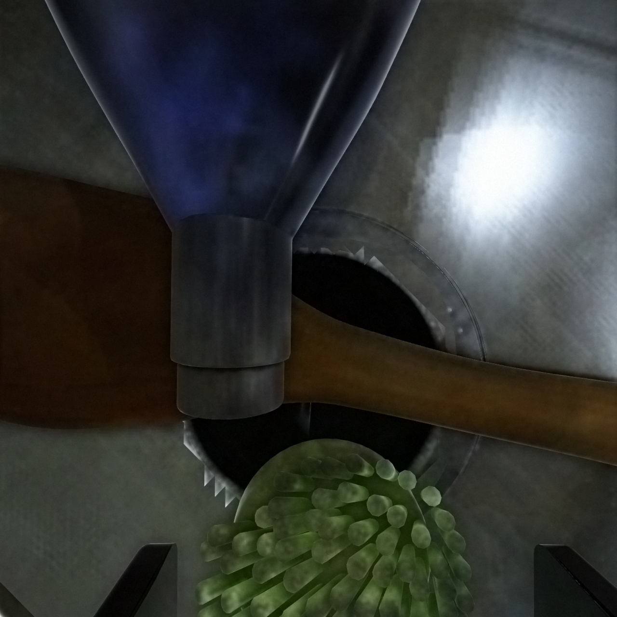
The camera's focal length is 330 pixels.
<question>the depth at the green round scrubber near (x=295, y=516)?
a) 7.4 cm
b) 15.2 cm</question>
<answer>a</answer>
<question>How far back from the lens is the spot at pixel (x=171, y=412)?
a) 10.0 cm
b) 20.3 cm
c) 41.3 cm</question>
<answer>a</answer>
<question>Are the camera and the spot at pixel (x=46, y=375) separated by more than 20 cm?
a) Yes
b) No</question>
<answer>b</answer>
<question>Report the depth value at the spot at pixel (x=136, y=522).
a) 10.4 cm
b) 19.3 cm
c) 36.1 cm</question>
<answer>a</answer>
